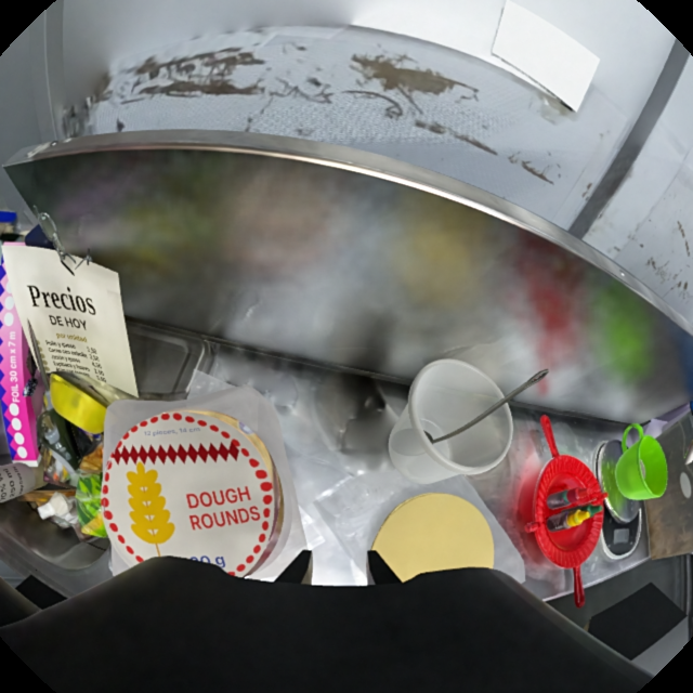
The cream menu card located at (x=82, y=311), left of the hand or right of it?
Left

Point (x=323, y=418), left of the hand or right of it?
Left

Point (x=590, y=383), left of the hand or right of it?
Right

Point (x=62, y=242), left of the hand or right of it?
Left

Looking down the gripper's axis, how far ahead of the tips is the cream menu card?
15.3 centimeters

Still short of point (x=590, y=383) after the jaws advance 15 centimeters straight ahead?
Yes

